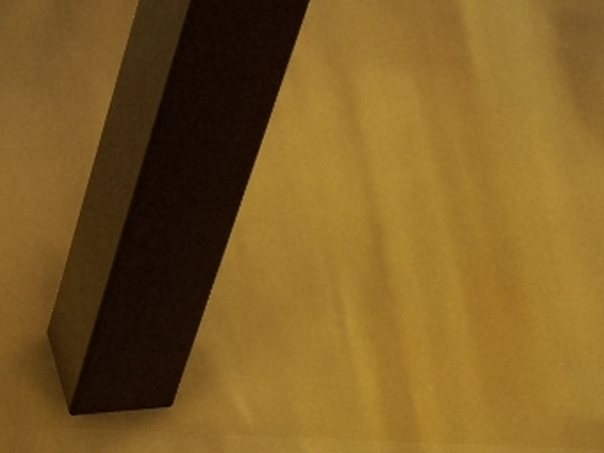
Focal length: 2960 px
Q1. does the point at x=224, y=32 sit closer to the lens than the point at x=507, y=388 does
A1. Yep

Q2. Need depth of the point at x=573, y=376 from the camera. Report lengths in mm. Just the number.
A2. 558

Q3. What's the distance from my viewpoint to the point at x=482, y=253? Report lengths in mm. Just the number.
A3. 573

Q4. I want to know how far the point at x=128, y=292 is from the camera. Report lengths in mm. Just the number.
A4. 499

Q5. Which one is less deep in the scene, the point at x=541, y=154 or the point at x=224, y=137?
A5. point at x=224, y=137

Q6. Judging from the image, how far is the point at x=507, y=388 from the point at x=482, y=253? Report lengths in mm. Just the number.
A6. 33

